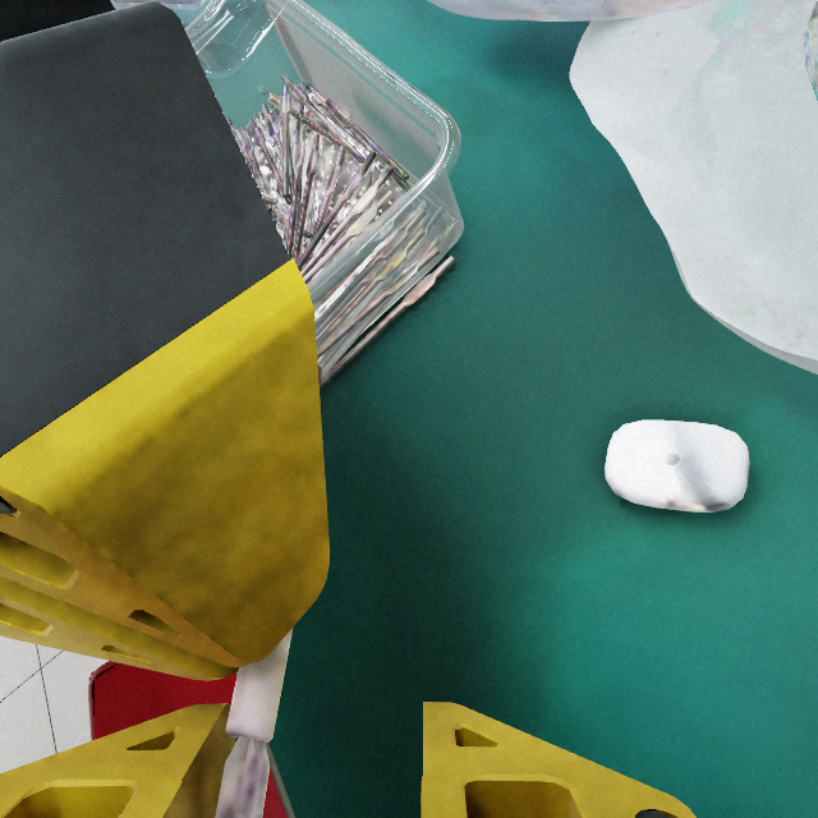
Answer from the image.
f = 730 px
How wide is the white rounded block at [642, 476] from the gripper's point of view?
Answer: Around 0.022 m.
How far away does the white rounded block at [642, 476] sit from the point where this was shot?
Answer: Around 0.185 m.
